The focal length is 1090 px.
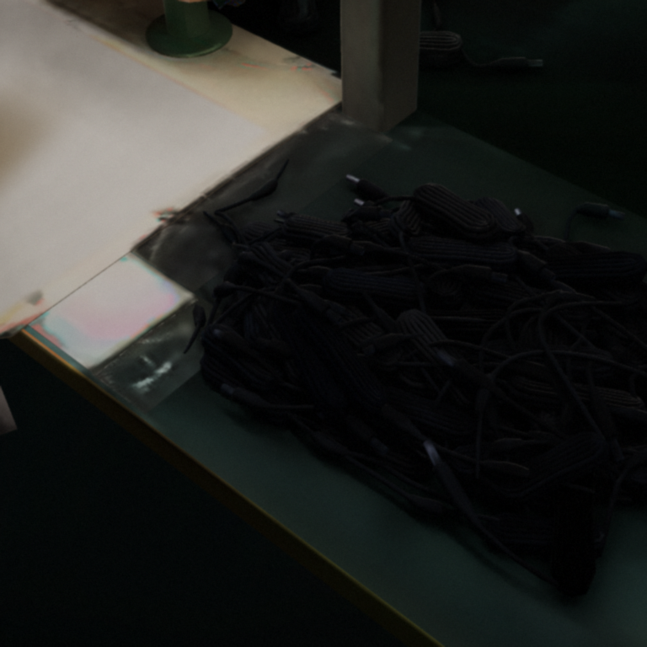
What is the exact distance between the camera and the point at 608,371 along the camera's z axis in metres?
0.684

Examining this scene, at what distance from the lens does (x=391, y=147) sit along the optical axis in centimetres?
90.6

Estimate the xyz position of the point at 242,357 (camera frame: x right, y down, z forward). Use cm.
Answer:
(-5.4, 2.3, 71.9)

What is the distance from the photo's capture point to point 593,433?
642 mm

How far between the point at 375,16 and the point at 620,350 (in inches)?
12.71

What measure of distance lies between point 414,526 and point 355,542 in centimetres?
3.7

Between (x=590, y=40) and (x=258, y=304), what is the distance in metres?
0.471

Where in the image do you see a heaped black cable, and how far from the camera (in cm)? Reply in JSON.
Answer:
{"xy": [317, 374], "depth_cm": 68.5}

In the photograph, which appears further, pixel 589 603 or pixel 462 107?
pixel 462 107

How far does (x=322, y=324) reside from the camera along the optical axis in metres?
0.703

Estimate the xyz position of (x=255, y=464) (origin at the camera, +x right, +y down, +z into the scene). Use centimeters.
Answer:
(-4.3, 8.9, 68.9)

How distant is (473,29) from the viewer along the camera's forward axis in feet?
3.366

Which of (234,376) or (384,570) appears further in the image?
(234,376)

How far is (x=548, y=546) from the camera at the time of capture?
632 millimetres

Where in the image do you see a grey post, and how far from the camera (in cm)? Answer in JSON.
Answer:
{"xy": [385, 42], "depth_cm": 85.7}

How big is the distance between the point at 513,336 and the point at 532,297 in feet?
0.096

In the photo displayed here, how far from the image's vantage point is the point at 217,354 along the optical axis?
0.729m

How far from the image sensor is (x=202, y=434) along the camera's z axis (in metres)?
0.706

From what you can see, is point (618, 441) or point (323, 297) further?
point (323, 297)
